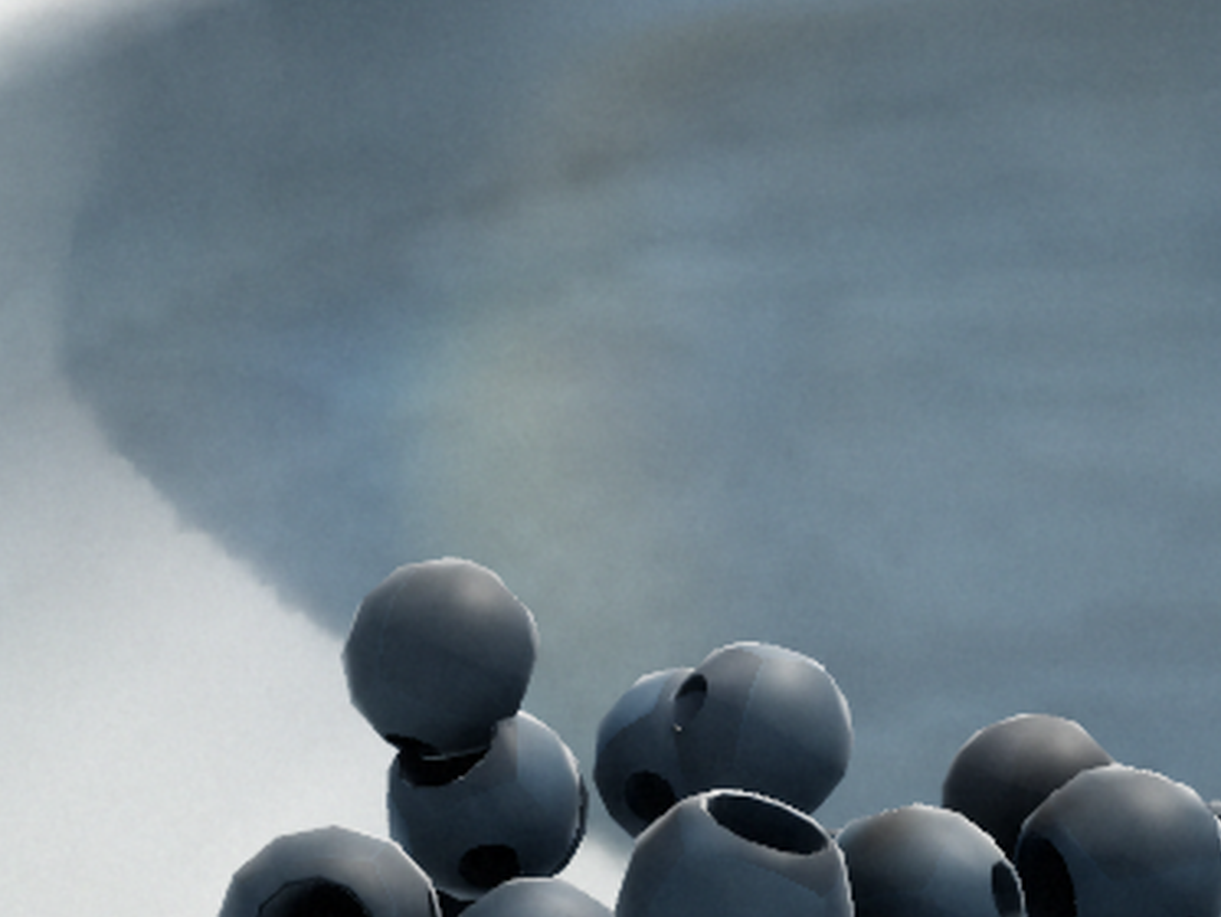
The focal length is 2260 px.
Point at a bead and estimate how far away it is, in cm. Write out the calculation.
Pixel: (427, 679)
Edge pixels: (371, 726), (508, 589)
Size in pixels = sqrt((508 - 371)**2 + (726 - 589)**2) = 194 px
Actual size ~ 1.7 cm
Depth = focal length * actual size / size in pixels = 2260 * 1.7 / 194 = 19.8 cm
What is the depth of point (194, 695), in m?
0.251
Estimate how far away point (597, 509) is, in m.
0.289
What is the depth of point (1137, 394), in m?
0.303
